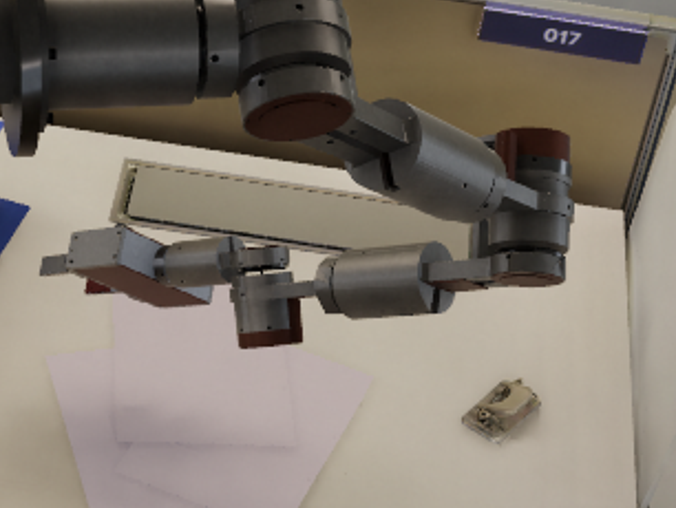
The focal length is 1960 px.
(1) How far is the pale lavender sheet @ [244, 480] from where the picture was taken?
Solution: 2.25 meters
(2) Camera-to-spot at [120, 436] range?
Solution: 2.28 meters
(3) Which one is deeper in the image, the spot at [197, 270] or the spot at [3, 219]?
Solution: the spot at [3, 219]
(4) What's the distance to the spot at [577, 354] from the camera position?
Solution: 2.50 meters
